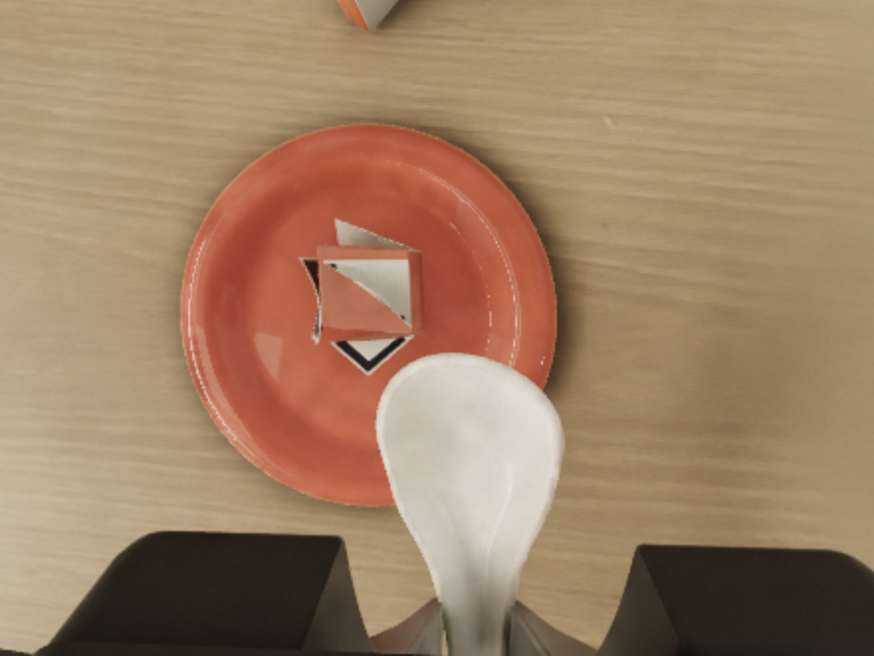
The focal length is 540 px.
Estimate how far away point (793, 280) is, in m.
0.185
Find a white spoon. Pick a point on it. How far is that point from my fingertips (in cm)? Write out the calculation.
Where the fingertips would meet: at (472, 612), depth ~ 14.5 cm
White spoon: at (440, 454), depth ~ 14.0 cm
Ahead = object depth - fingertip depth = 14.0 - 14.5 = -0.5 cm
Right of the fingertips ~ -0.8 cm
Down from the fingertips ~ -4.4 cm
Distance = sqrt(ahead**2 + right**2 + down**2) = sqrt((-0.5)**2 + (-0.8)**2 + (-4.4)**2) = 4.5 cm
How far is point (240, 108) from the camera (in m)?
0.197
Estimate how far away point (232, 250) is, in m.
0.191
